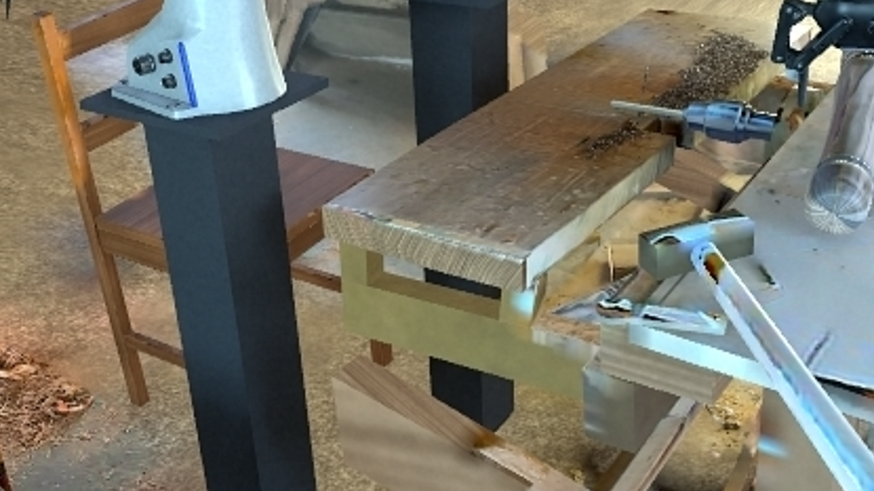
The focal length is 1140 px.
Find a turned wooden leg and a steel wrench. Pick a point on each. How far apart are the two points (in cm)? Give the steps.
Turned wooden leg: at (832, 201), depth: about 103.1 cm
Steel wrench: at (626, 310), depth: about 98.2 cm
Difference in the image plane: about 22.0 cm
Depth difference = 103.1 - 98.2 = 4.9 cm
Total distance = sqrt(difference in the image plane^2 + depth difference^2) = sqrt(22.0^2 + 4.9^2) = 22.5 cm
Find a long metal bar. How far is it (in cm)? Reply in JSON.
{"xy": [677, 256], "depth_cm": 102.0}
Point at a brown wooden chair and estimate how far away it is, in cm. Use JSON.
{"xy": [135, 228], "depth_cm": 207.7}
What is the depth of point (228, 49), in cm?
130.3
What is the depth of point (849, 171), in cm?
104.4
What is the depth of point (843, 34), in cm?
105.3
